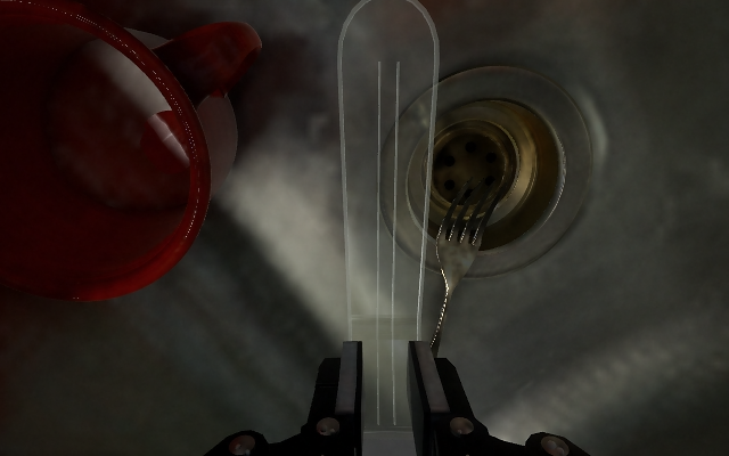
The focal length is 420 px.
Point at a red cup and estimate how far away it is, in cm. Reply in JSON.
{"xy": [37, 206], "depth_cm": 16.3}
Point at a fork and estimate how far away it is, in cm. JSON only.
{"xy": [450, 265], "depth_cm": 23.2}
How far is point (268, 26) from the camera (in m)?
0.184
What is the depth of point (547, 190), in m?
0.239
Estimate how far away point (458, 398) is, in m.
0.115
